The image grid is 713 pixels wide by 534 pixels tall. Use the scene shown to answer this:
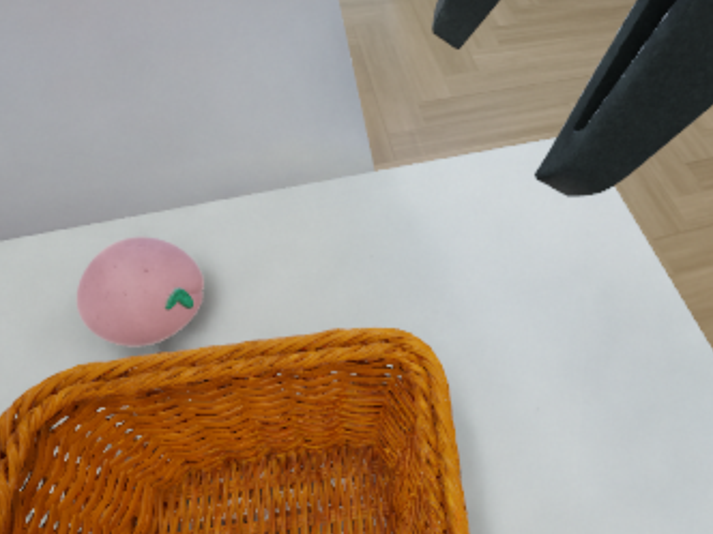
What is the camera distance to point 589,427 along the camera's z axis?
0.976 ft

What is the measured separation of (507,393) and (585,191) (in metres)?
0.27

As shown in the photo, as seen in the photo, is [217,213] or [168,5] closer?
[168,5]

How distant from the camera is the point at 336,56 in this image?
1.379 feet

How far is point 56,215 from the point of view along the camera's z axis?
1.665ft

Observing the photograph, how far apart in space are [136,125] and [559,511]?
0.39 metres

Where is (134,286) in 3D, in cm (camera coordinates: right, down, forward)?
(-11.3, 1.3, 36.7)

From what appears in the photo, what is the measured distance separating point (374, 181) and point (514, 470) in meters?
0.26

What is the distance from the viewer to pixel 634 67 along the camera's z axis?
68 mm

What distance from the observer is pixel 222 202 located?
0.47 meters

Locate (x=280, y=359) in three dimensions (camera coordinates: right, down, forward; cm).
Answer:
(-2.7, 4.6, 27.7)

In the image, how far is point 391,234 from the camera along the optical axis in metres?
0.42

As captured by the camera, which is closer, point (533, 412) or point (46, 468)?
point (46, 468)

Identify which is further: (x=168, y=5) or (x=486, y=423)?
(x=168, y=5)

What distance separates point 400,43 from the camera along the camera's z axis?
6.175 ft

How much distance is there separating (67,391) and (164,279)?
99 millimetres

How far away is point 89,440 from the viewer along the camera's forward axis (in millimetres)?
302
